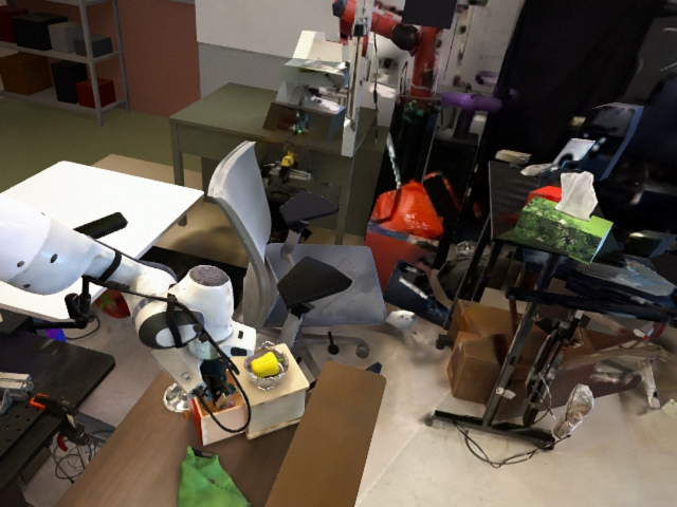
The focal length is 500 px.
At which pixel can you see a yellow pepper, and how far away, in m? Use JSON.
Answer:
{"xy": [267, 367], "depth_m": 1.095}

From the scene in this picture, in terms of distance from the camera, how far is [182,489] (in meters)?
0.985

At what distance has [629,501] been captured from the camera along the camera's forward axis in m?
1.861

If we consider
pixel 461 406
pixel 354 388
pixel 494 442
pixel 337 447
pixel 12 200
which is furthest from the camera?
pixel 461 406

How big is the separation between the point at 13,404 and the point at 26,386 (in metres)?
0.042

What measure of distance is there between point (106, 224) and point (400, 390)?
4.853ft

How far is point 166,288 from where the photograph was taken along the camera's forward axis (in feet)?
2.957

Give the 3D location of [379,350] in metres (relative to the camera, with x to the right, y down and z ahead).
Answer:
(0.194, 0.462, 2.374)

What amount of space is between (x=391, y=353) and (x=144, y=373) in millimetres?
1107

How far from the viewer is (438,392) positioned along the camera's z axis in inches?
86.50

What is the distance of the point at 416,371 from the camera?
2.288 m

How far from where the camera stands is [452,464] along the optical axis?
1.907 m

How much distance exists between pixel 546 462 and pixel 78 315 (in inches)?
69.51

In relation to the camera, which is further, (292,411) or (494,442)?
(494,442)

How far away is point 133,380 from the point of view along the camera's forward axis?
2.067 metres

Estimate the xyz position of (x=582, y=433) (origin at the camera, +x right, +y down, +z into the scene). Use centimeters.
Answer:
(102.7, 76.0, 209.7)

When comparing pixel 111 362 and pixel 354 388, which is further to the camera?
pixel 111 362

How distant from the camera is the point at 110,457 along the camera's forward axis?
1.037 metres
